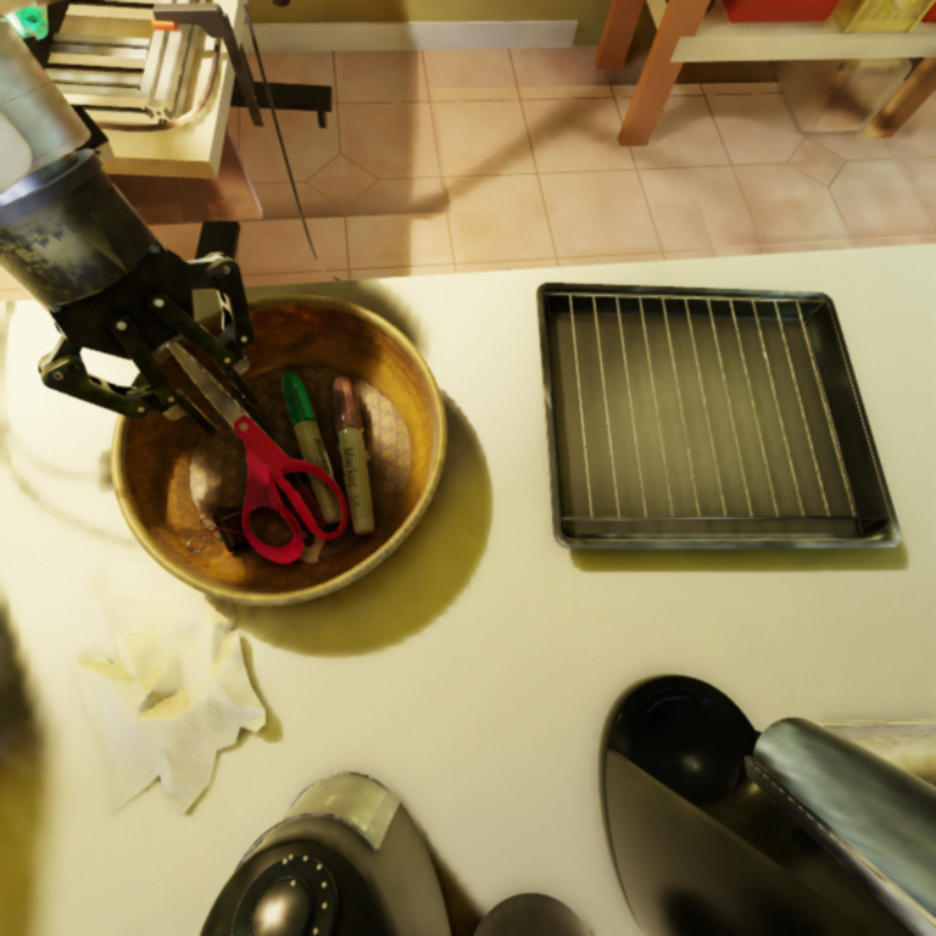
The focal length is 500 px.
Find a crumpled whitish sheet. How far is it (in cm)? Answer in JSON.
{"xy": [163, 639], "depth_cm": 37.1}
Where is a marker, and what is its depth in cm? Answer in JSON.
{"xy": [344, 422], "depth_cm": 41.2}
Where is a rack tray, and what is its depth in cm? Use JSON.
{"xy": [875, 518], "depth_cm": 41.7}
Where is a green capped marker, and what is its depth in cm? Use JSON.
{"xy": [310, 451], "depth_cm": 40.4}
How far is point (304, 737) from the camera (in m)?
0.361
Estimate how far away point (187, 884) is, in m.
0.330
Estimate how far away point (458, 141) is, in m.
1.814
